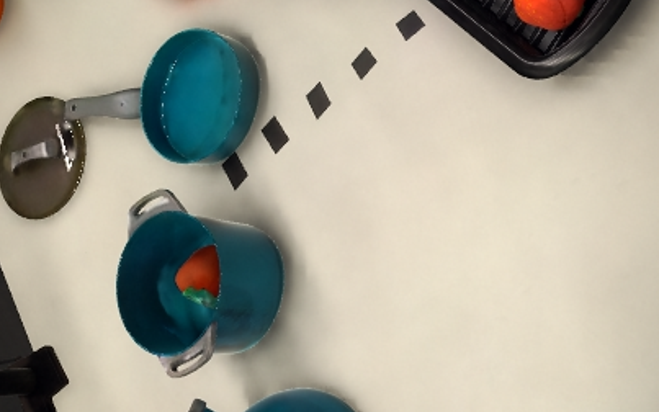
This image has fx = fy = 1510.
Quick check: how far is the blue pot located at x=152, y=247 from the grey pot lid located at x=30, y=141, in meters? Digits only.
0.23
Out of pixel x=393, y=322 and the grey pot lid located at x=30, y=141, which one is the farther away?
grey pot lid located at x=30, y=141
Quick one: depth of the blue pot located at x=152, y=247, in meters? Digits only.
1.23
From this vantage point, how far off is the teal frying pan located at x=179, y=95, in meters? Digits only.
1.30
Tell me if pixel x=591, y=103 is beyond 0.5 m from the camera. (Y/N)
Y
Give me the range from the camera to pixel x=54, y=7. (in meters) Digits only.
1.41
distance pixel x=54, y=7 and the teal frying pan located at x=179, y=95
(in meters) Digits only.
0.19
